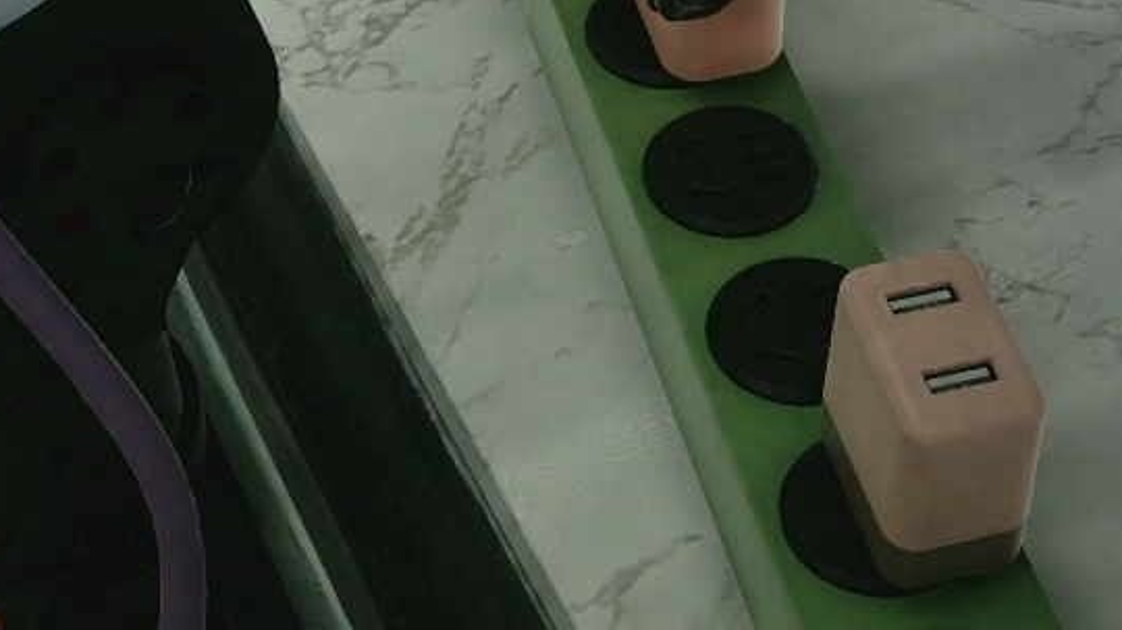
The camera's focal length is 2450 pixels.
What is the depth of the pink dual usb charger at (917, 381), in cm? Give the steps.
Physical size ≈ 5.9 cm
Opposite edges: (868, 266), (997, 567)
Size in the image = √((997 - 868)² + (567 - 266)²) = 327 px
Distance = focal length × physical size / size in the image = 2450 × 5.9 / 327 = 44.2 cm
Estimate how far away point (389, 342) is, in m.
0.532
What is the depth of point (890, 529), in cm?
42.6
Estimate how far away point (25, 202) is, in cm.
38.9
